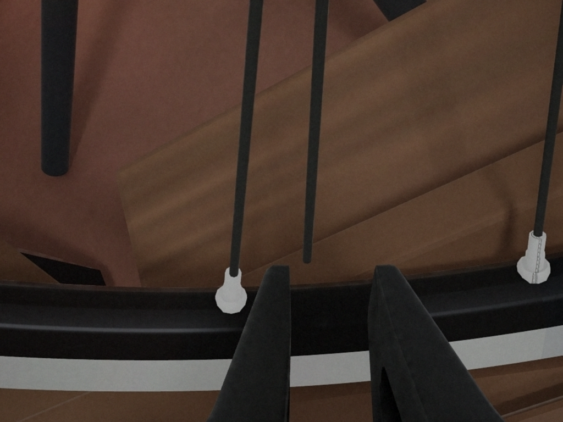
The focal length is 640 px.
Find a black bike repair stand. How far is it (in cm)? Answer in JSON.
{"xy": [56, 122], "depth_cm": 66.9}
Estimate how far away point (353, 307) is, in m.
0.14
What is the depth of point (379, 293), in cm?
9.3
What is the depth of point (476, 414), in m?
0.07
